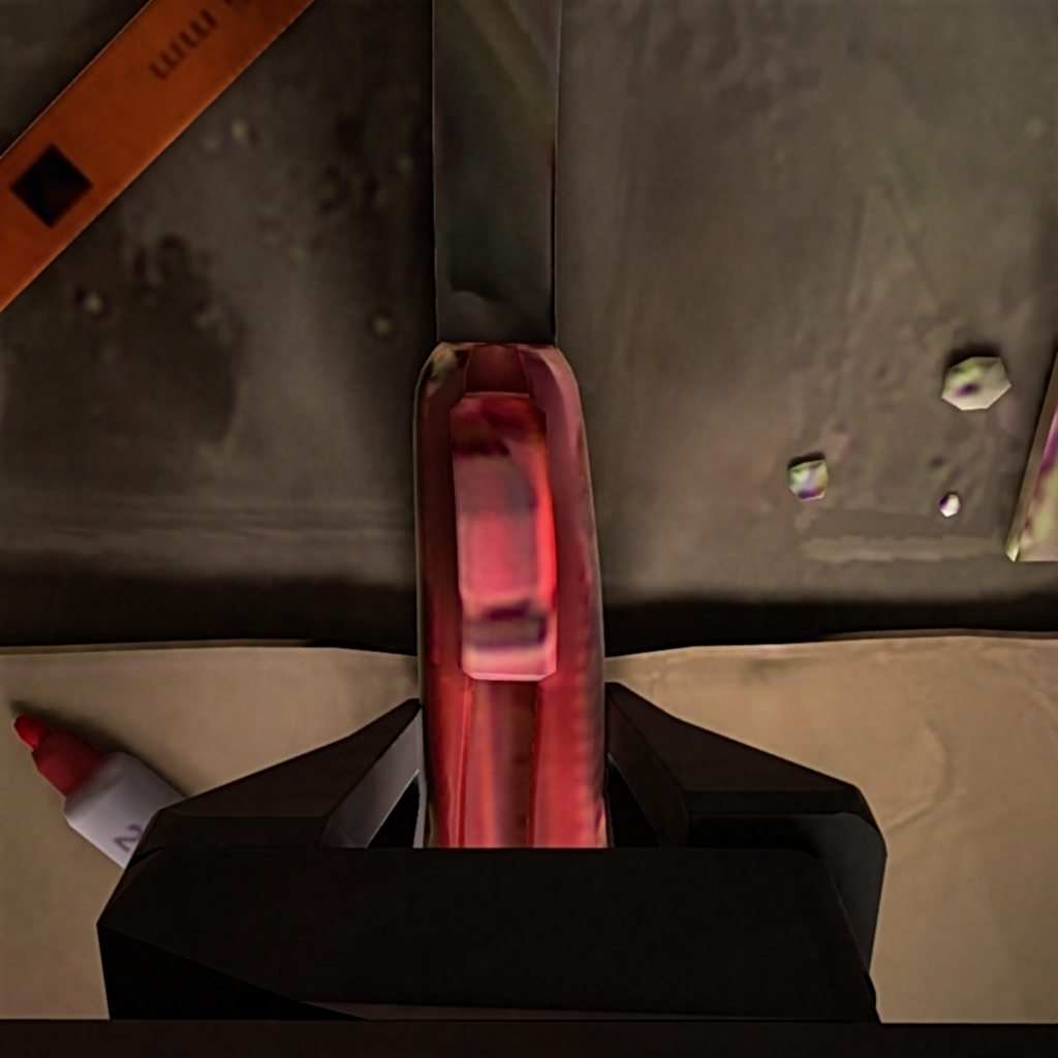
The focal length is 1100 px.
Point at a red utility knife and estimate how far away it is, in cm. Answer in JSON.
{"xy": [473, 565], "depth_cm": 16.5}
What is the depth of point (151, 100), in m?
0.160
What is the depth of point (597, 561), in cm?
17.1
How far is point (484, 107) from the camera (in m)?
0.152
